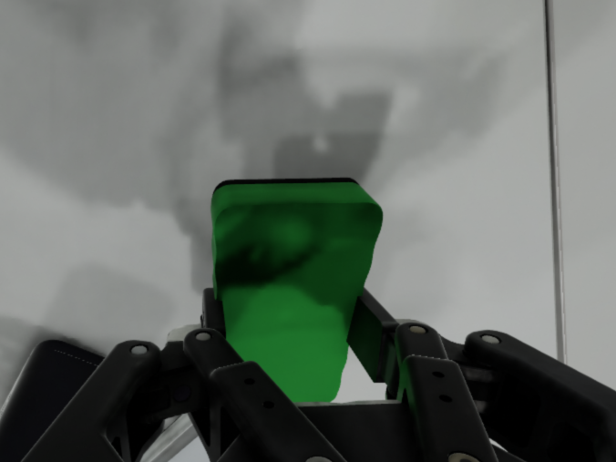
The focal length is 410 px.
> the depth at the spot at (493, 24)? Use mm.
The distance from the camera to the spot at (493, 24) is 193 millimeters.
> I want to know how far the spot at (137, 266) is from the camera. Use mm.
Looking through the camera, the spot at (137, 266) is about 207 millimeters away.
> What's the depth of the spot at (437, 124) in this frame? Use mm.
The depth of the spot at (437, 124) is 210 millimeters.
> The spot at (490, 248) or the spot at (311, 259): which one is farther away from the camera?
Given the spot at (490, 248) and the spot at (311, 259), the farther one from the lens is the spot at (490, 248).
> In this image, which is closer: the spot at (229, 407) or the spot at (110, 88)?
Between the spot at (229, 407) and the spot at (110, 88), the one more in the foreground is the spot at (229, 407).
